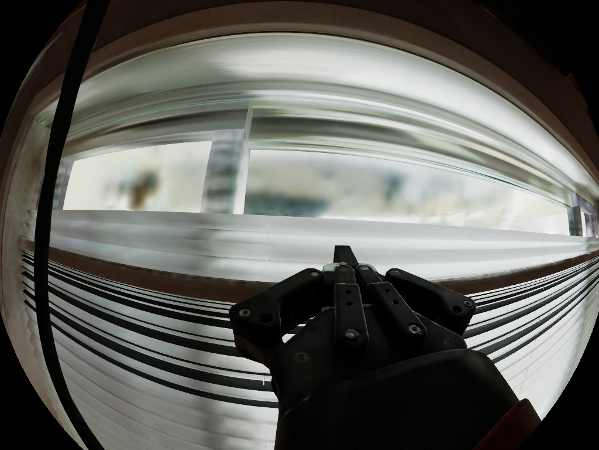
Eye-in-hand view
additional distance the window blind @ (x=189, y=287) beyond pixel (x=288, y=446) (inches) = 5.0
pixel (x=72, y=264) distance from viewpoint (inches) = 6.0
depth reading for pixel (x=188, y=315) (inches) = 6.6
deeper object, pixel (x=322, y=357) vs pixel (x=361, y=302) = pixel (x=361, y=302)
